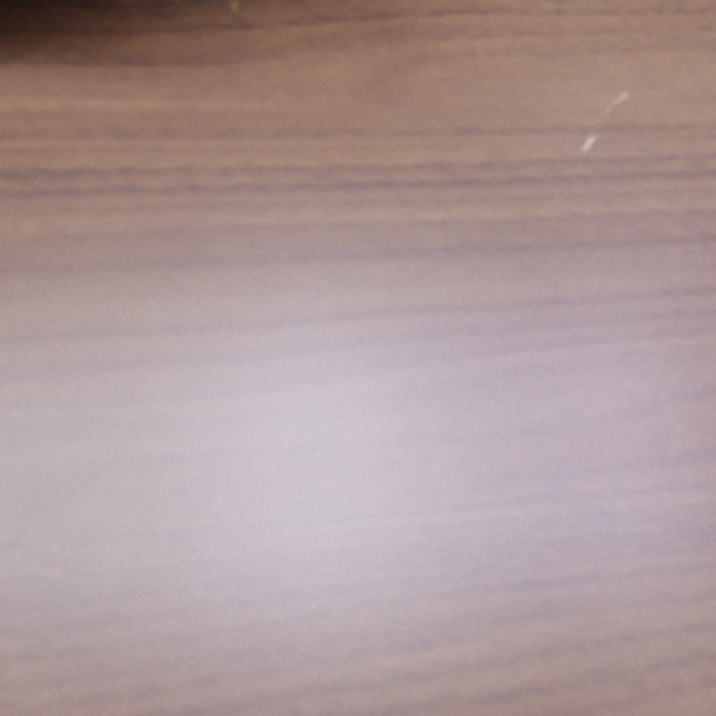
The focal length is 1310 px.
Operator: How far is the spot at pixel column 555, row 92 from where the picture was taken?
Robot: Roughly 327 millimeters from the viewpoint.
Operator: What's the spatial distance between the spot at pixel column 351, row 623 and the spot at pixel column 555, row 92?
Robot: Around 142 millimeters.
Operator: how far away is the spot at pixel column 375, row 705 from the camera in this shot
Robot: It's roughly 265 millimeters from the lens.
